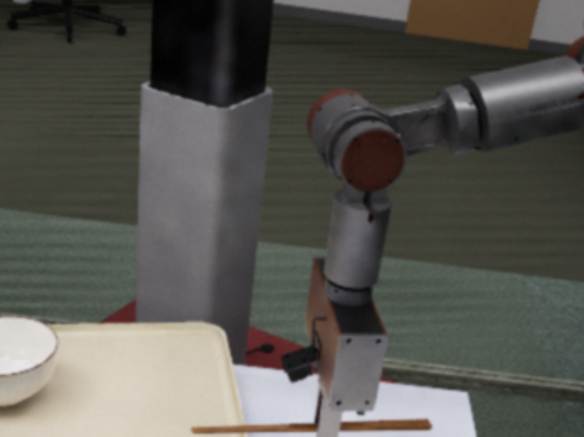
The spot at 155,51 is how far from the camera in metres?
Answer:
1.12 metres
Distance to the spot at 547,305 exceeds distance to the spot at 86,320 by how much in metres?
Answer:
0.33 metres
Can you tell how far the spot at 105,266 is from the camera in metres?
Answer:
2.46 metres
Estimate the camera's range to the spot at 542,402. Measure in metres.
Answer:
2.06 metres
How much distance separates the camera from the spot at 128,234 in metres?
Answer:
2.66 metres
Looking at this photo, what's the depth of the spot at 155,232 in metres?
Answer:
1.22 metres
Measure the spot at 542,402 to the spot at 547,305, straight line. Measure in metres.
Answer:
0.53 metres
